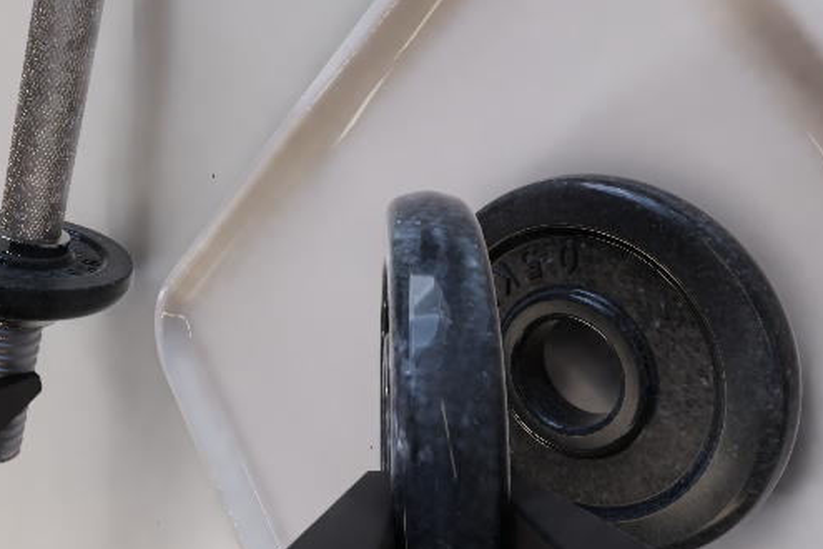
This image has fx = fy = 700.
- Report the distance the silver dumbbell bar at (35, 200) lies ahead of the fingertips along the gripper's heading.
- 19.3cm.
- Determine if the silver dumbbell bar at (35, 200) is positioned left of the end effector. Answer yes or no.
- Yes.
